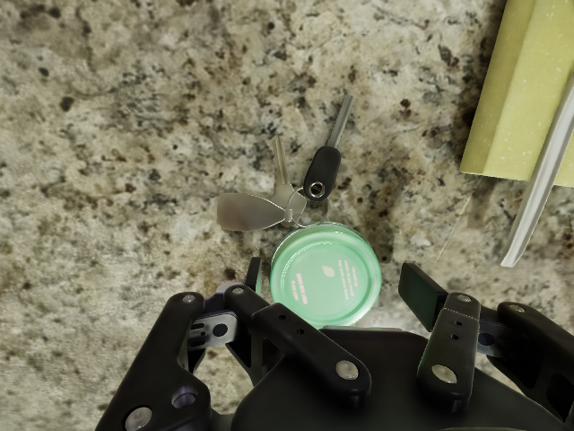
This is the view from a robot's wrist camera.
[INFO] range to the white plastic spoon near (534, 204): 14 cm
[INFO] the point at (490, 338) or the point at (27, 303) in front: The point at (490, 338)
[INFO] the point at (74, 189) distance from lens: 16 cm
